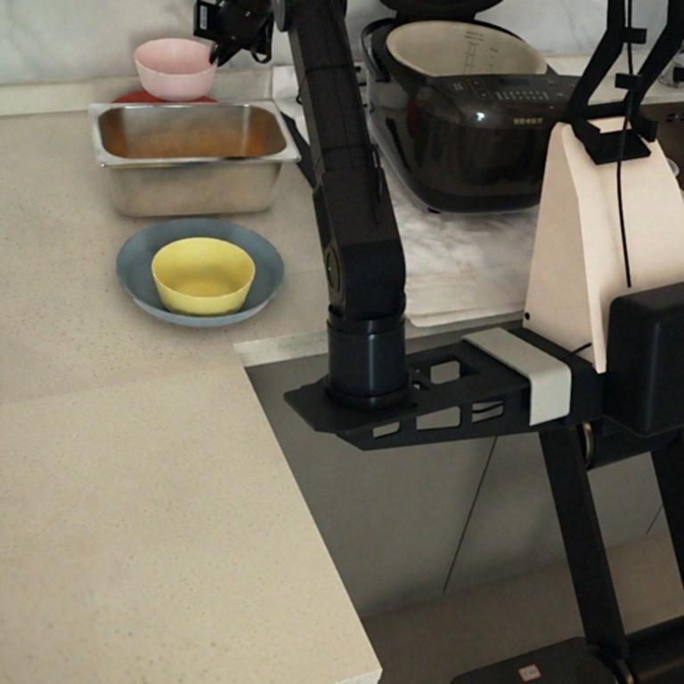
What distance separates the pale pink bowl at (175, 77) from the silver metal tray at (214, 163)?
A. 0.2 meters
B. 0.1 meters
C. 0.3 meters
A
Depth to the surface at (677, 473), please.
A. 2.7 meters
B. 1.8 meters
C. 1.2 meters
C
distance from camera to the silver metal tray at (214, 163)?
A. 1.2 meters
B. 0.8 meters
A
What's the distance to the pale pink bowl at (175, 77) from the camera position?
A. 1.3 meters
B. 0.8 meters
A
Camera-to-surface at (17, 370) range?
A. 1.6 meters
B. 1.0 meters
B
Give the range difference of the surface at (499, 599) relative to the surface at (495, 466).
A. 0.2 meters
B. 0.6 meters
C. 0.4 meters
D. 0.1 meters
C
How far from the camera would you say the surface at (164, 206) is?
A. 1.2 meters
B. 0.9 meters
A
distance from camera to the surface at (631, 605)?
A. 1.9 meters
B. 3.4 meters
A
